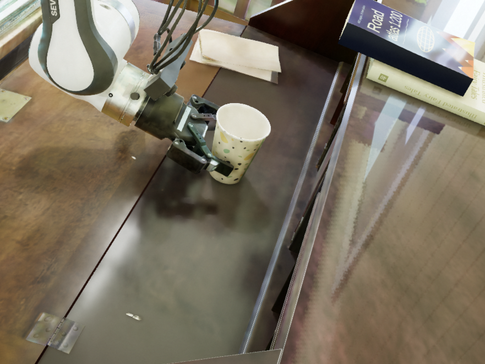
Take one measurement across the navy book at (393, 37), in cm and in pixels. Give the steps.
Real size ≈ 19.4 cm
Edges: (346, 18), (473, 71)
Size in pixels = √((473 − 346)² + (71 − 18)²) = 138 px
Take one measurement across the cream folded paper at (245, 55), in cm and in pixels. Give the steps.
Real size ≈ 18.2 cm
Edges: (195, 42), (280, 65)
Size in pixels = √((280 − 195)² + (65 − 42)²) = 88 px
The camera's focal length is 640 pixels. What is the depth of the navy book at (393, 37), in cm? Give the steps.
Distance = focal length × real size ÷ size in pixels = 640 × 19.4 ÷ 138 = 90.0 cm
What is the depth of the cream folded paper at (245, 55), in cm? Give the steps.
Distance = focal length × real size ÷ size in pixels = 640 × 18.2 ÷ 88 = 132.4 cm
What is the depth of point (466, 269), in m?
0.689
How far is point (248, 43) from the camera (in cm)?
135.2
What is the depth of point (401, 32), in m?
0.912
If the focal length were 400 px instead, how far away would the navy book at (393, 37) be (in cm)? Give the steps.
Distance = focal length × real size ÷ size in pixels = 400 × 19.4 ÷ 138 = 56.2 cm
